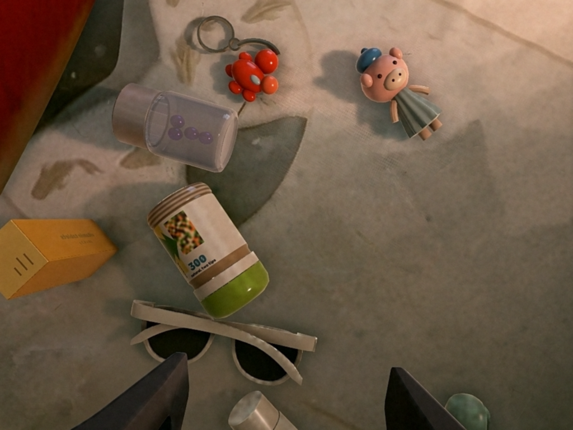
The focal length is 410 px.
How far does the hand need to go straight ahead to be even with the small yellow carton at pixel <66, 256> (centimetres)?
10 cm
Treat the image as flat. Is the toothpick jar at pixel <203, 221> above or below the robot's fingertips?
above
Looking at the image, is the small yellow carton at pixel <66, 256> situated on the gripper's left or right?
left
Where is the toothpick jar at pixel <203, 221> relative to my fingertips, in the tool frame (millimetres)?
left by 54 mm, down by 15 mm, forward by 131 mm
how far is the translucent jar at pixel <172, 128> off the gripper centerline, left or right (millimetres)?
left by 74 mm
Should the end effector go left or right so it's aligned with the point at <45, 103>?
left
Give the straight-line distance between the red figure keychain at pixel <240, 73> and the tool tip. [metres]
0.21 m
